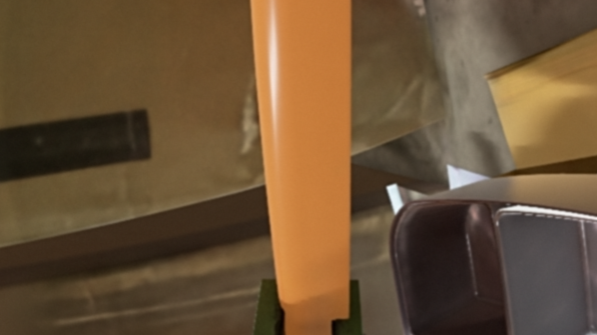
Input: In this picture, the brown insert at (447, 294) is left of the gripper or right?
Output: Right.
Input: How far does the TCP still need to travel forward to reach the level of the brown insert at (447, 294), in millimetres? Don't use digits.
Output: One hundred fifty millimetres.
